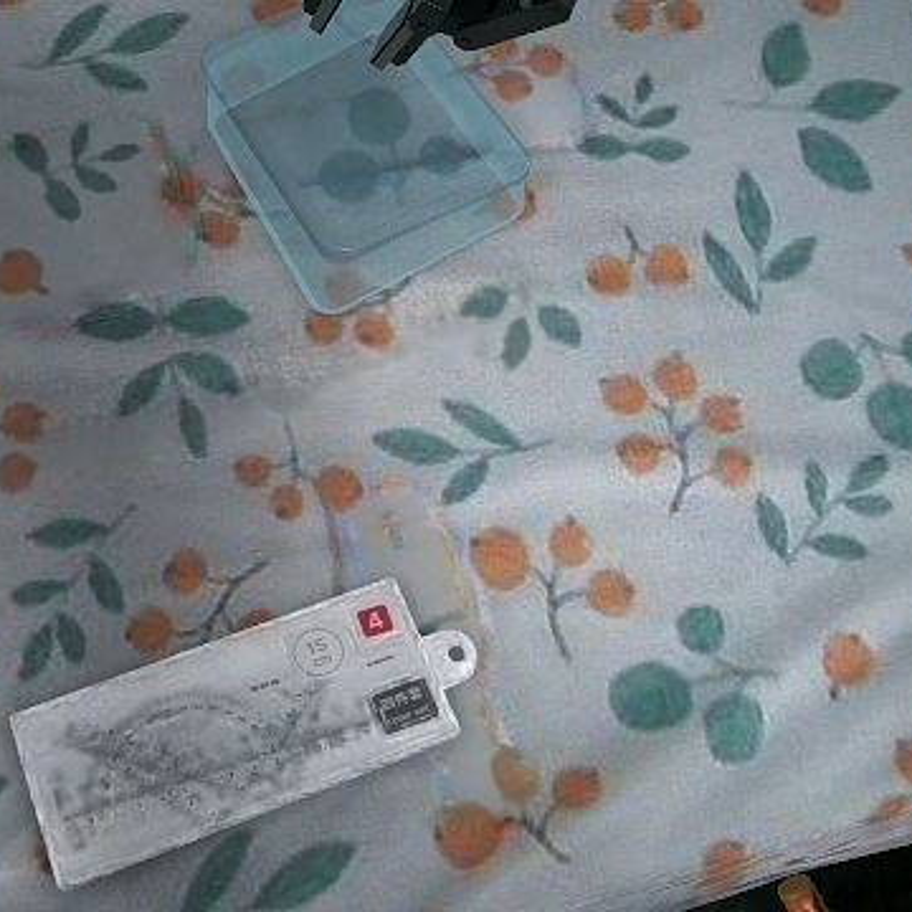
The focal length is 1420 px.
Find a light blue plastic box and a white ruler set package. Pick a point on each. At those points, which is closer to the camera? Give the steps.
Light blue plastic box: at (373, 272), depth ≈ 68.0 cm
White ruler set package: at (244, 700), depth ≈ 60.8 cm
Comparison: 60.8 < 68.0
Answer: white ruler set package
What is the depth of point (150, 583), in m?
0.64
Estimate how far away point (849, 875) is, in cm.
110.8
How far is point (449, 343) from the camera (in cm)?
68.8
